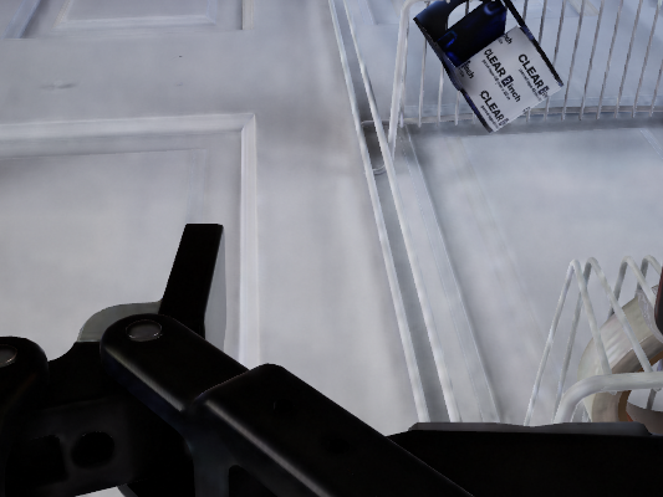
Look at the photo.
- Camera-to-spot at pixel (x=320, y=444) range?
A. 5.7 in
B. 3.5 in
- B.
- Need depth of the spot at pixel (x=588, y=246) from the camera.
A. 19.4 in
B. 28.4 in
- A.
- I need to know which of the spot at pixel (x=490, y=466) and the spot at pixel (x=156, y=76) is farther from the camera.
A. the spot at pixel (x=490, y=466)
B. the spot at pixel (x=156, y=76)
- B.
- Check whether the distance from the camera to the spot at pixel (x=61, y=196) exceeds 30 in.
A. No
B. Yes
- A.
